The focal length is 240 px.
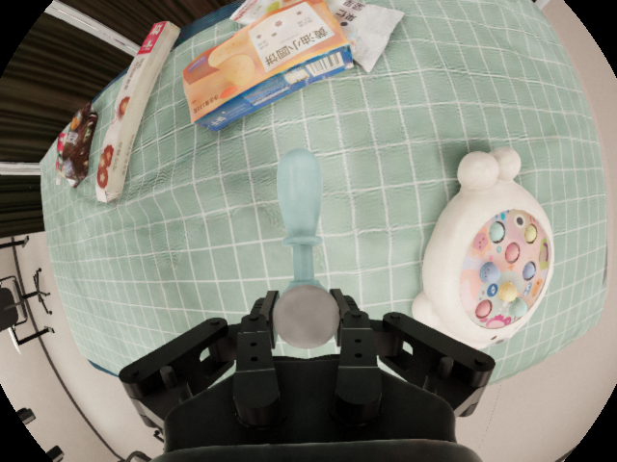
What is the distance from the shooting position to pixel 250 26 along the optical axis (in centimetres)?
19.9

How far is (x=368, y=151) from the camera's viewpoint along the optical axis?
25.5cm

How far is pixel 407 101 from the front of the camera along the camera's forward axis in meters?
0.239

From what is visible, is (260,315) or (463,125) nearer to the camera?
(260,315)

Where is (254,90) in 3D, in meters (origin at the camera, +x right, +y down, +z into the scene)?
(-0.059, -0.152, 0.222)

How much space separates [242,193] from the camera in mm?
285

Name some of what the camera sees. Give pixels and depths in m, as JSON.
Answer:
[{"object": "blue toy hammer", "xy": [306, 322], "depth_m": 0.111}, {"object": "dark brown snack bag", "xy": [85, 133], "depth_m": 0.307}, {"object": "white mole toy", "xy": [509, 228], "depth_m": 0.191}]

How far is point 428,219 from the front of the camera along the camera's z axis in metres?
0.246

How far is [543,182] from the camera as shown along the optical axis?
0.210 m

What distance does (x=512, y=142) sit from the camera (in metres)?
0.216

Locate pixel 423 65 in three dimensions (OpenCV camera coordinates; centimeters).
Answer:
(14.2, -20.4, 21.9)

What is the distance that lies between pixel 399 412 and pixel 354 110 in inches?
11.10

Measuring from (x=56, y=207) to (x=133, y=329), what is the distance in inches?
17.43

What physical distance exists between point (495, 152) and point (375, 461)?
28.3 centimetres

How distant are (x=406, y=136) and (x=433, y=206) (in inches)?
3.42

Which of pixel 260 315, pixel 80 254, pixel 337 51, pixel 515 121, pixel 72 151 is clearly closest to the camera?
pixel 260 315

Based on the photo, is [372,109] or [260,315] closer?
[260,315]

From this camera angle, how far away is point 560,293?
21.8 cm
